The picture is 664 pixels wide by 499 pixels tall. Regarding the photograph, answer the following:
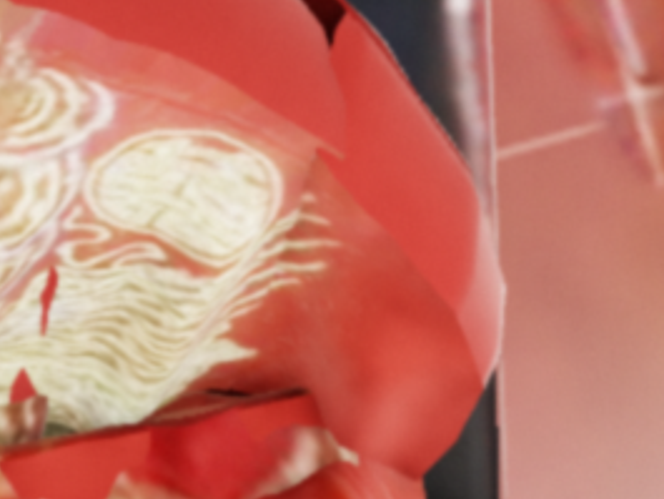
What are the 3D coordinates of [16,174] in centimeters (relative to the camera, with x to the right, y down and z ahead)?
(-7.2, -1.7, 27.0)

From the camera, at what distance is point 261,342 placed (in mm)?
363

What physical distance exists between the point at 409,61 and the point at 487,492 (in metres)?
0.16

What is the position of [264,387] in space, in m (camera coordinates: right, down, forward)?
(-0.022, 0.045, 0.386)

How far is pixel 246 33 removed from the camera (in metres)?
0.27

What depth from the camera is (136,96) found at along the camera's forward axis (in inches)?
10.37

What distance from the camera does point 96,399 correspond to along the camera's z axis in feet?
1.21

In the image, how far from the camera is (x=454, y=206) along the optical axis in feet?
1.00

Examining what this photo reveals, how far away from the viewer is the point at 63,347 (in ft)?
1.14

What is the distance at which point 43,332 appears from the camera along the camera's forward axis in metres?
0.34

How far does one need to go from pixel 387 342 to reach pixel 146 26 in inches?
4.23

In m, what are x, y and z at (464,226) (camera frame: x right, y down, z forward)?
(0.034, -0.006, 0.306)

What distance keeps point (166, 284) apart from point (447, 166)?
81 millimetres

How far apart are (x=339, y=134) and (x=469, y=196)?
49 millimetres

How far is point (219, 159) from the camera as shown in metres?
0.29

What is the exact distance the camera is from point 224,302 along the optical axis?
33.3 centimetres
